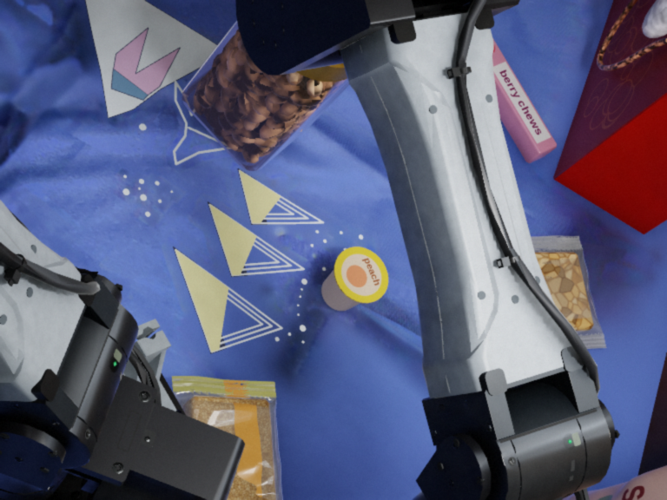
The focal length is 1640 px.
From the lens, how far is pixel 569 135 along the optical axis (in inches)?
49.55

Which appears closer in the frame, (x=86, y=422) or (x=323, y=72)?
(x=86, y=422)

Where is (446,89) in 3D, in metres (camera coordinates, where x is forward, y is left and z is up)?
(0.786, -0.054, 0.077)

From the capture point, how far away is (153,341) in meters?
0.90

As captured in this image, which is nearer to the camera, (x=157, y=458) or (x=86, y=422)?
(x=86, y=422)

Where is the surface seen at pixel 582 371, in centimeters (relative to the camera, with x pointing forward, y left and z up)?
(80.0, -12.1, -5.9)

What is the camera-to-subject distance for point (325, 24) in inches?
31.48

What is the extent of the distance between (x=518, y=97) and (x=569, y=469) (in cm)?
49.4

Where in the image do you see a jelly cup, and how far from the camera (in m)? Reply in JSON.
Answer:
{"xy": [357, 277], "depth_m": 1.090}

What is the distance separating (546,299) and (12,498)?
28.5cm

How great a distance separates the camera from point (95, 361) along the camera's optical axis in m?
0.72

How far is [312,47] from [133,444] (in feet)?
0.70

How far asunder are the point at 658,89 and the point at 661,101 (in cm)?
1.2

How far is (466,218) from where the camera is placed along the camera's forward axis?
78.2 centimetres

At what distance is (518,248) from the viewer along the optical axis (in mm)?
792

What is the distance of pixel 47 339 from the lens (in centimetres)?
68.0

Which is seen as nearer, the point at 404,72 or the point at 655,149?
the point at 404,72

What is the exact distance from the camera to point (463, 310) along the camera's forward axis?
78.1 cm
